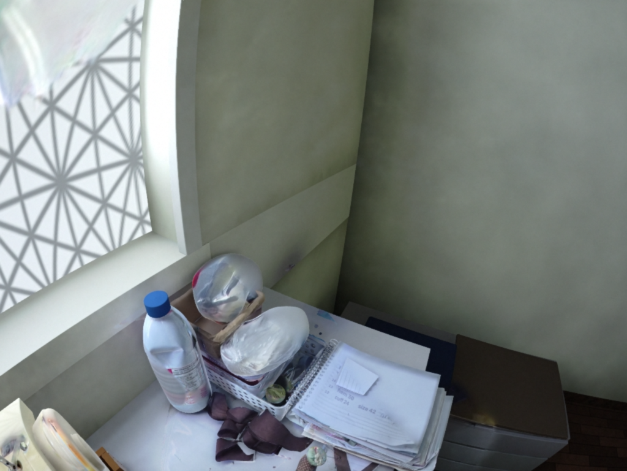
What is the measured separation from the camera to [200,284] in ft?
1.545

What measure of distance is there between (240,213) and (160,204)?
0.554 feet

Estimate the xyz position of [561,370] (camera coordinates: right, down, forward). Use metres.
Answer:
(1.316, 0.718, 1.054)

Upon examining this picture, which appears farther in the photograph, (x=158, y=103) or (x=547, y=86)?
(x=547, y=86)

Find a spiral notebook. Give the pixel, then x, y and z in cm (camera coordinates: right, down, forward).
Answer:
[384, 398], at (11.8, 26.8, 42.5)

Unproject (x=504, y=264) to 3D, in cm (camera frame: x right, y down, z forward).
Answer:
(80.6, 12.0, 106.1)

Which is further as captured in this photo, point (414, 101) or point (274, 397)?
point (414, 101)

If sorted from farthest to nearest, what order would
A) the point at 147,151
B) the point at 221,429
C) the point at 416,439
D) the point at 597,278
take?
the point at 597,278, the point at 147,151, the point at 221,429, the point at 416,439

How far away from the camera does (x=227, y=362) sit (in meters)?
0.389

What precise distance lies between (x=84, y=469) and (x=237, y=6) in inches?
24.95

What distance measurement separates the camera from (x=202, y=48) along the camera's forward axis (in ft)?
1.216

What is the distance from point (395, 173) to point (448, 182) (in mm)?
218

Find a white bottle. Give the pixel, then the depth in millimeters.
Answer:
(166, 343), 341 millimeters

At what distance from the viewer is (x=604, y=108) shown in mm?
635

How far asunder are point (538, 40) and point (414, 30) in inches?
18.97

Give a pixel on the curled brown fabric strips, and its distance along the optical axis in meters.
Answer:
(265, 432), 0.382 meters

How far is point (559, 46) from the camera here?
0.640 metres

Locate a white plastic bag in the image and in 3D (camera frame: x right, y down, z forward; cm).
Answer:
(251,351), at (-8.8, 16.6, 39.3)

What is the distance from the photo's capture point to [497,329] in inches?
46.16

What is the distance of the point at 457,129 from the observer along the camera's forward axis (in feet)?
3.178

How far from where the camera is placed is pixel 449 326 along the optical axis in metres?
1.291
